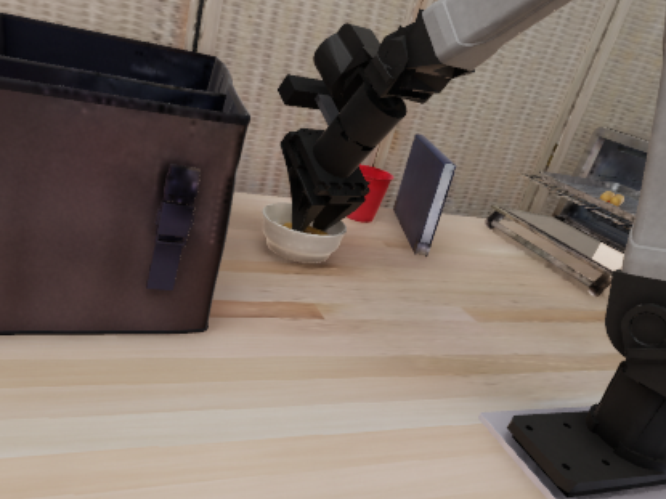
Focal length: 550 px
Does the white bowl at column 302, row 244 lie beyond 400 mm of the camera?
yes
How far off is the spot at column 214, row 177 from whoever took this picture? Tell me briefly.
Roughly 427 mm from the viewpoint.
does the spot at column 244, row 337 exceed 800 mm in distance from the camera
no
